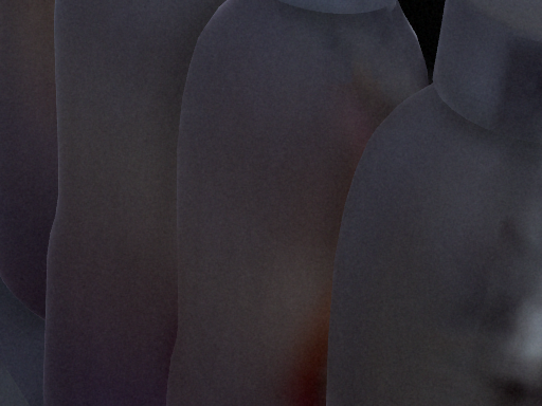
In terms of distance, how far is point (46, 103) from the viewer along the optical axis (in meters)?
0.431

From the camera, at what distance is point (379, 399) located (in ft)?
0.897

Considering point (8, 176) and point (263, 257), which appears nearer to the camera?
point (263, 257)

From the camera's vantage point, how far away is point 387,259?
263 mm

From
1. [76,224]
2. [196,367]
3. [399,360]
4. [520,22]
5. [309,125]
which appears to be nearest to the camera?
[520,22]

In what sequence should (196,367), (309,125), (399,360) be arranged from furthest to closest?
1. (196,367)
2. (309,125)
3. (399,360)

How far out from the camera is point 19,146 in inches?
17.45

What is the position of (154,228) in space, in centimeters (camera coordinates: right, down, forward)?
(-3.0, 0.7, 37.8)

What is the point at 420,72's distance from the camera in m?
0.317

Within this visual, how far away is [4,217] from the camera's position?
46.6 centimetres

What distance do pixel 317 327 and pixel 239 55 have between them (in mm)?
64

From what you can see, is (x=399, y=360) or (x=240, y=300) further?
(x=240, y=300)

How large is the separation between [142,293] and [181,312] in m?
0.039

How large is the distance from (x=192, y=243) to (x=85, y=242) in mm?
64

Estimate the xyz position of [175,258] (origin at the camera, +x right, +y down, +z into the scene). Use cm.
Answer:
(-2.5, 1.4, 38.4)

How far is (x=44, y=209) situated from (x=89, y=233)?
0.068 meters

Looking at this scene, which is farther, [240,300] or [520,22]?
[240,300]

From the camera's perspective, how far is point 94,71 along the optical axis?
0.358 meters

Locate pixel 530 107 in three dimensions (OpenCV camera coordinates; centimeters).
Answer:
(4.3, -1.6, 24.8)

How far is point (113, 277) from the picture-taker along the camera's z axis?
15.25 inches

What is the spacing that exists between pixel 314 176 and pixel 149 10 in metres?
0.067

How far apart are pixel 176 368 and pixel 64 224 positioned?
0.188ft

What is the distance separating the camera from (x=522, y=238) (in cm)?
25.2
